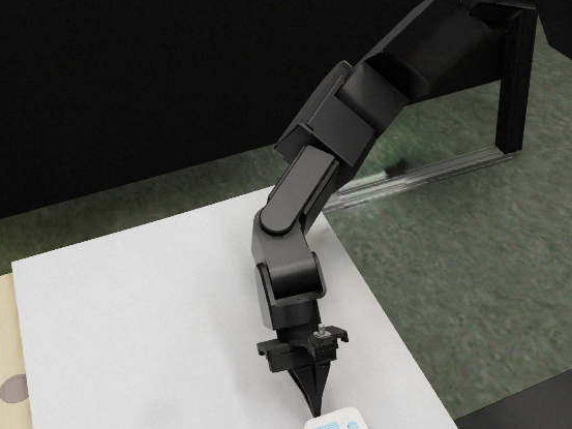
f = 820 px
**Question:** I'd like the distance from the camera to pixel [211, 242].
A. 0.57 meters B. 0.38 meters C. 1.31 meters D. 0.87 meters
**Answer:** C.

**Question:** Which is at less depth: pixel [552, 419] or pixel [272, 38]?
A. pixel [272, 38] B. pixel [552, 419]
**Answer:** B.

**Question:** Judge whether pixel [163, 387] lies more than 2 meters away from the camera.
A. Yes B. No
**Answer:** B.

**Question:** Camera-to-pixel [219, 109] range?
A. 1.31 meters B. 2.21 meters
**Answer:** B.

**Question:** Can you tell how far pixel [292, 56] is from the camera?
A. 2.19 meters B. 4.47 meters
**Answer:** A.

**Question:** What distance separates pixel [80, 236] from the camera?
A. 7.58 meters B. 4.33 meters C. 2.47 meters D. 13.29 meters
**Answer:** C.

